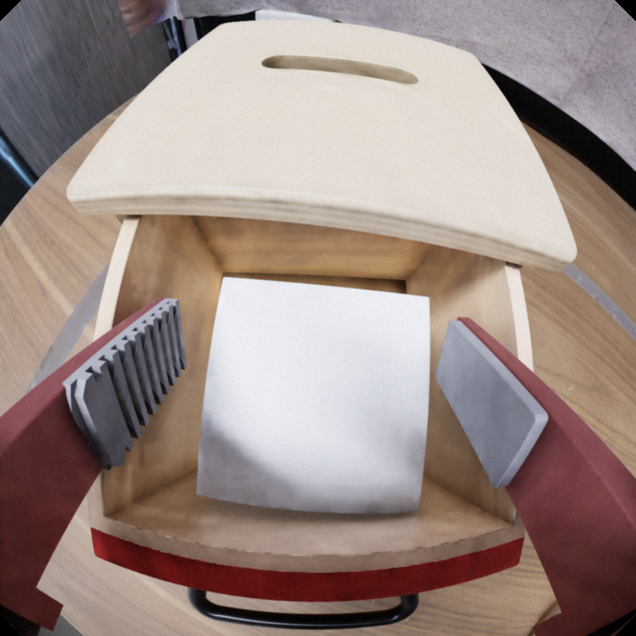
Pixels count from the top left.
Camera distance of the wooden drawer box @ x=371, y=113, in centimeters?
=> I'd estimate 7.2cm.
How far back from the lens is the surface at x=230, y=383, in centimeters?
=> The depth is 8.0cm.
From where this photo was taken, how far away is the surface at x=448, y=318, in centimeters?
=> About 10.7cm.
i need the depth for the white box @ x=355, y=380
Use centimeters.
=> I'd estimate 8.2cm.
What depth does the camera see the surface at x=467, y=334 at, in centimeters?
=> 6.5cm.
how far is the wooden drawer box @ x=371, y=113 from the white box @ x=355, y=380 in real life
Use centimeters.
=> Straight line: 7.7cm.
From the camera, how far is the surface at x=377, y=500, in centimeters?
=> It's about 7.3cm away.
